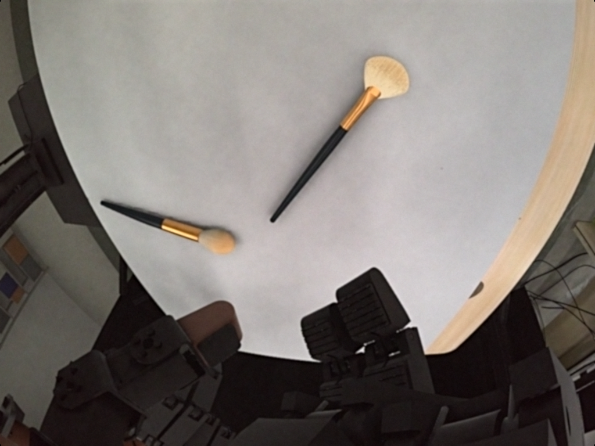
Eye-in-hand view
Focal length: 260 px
(1) how far away is the spot at pixel (451, 97) from the camera in this shot
In cm, please. Tell me briefly.
Solution: Roughly 13.8 cm from the viewpoint.
(2) Measure how far the spot at pixel (161, 409) and the spot at pixel (132, 399) are from each other. In cm, please. Tell me briefly.
Solution: About 15.5 cm.
(3) Range to the spot at pixel (315, 205), in cm? Tell me briefly.
Solution: 21.7 cm, roughly.
(4) Distance of the spot at pixel (452, 240) from the lens, in cm? Tell me briefly.
Solution: Around 21.9 cm.
(5) Give the depth of the spot at pixel (317, 383) relative to the camera. In cm, please. Tell me briefly.
Solution: Its depth is about 104.6 cm.
